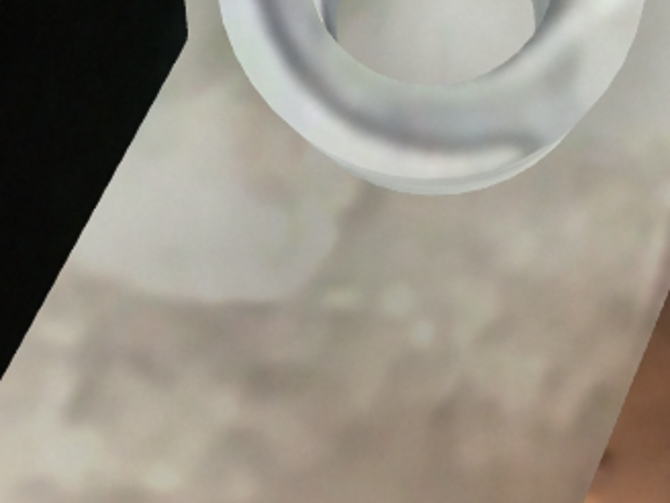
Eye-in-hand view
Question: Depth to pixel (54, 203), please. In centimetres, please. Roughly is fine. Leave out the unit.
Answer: 8

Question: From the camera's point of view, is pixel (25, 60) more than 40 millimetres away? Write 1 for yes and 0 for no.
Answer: 1

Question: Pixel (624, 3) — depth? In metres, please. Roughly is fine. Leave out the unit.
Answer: 0.10

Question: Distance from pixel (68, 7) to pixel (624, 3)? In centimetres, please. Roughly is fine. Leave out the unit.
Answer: 5

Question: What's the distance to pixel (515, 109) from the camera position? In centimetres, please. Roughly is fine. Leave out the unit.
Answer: 10

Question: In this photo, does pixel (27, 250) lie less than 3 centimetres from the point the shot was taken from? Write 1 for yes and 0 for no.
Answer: 0

